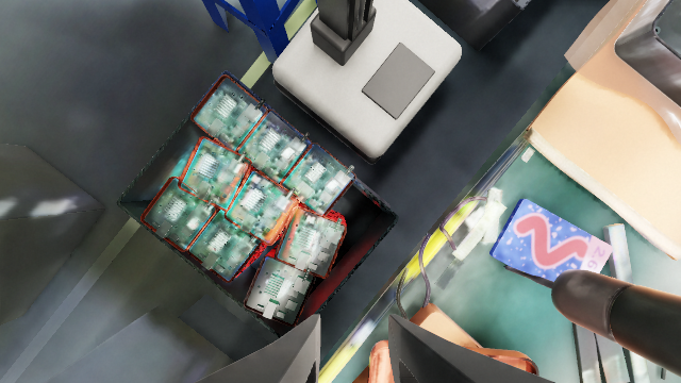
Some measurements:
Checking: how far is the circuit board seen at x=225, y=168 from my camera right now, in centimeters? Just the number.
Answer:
49.7
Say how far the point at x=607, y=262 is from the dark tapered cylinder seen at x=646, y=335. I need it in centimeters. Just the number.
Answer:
12.9
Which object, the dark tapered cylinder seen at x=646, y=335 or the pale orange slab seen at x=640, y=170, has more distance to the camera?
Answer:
pale orange slab
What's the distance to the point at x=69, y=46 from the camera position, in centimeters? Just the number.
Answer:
90.2
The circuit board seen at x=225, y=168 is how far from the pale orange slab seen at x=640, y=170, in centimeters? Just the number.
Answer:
59.5
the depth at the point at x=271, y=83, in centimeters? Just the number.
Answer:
91.3
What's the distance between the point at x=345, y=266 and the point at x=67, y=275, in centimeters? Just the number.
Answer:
121.5
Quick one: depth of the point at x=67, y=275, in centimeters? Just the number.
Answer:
93.4
